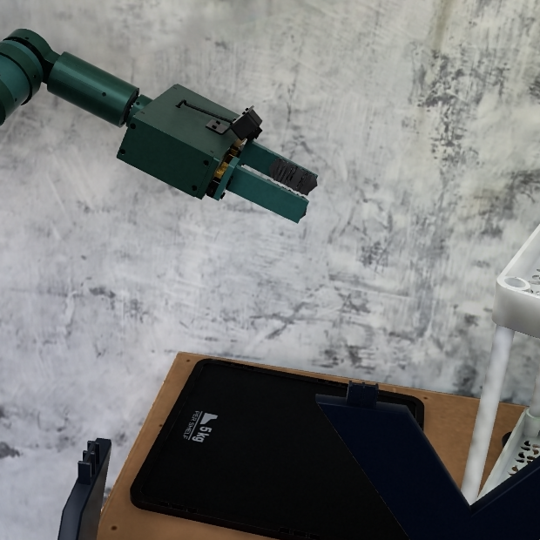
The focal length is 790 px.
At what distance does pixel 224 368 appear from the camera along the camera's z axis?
3.067 feet

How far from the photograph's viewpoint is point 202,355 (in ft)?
3.17

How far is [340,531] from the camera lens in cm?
71.8

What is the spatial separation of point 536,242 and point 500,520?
0.900ft

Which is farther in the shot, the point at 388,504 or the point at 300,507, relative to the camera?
the point at 300,507

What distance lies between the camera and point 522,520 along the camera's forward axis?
1.190 feet

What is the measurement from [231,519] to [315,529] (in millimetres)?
76

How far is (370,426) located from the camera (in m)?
0.35

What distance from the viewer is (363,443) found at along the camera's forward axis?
0.35 meters

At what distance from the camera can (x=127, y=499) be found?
73.9 centimetres

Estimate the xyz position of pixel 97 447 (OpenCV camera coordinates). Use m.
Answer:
(-0.064, 0.066, 0.294)

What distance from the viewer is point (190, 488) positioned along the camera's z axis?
75.1 centimetres

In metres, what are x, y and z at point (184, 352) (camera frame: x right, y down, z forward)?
(-0.105, 0.101, 0.970)

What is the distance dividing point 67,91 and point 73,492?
547mm

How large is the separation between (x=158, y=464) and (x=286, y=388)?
19.3 cm

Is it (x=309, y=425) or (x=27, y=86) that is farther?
(x=309, y=425)

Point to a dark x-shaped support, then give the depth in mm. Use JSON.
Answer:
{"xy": [522, 515], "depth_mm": 361}

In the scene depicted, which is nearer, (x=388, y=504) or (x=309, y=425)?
(x=388, y=504)
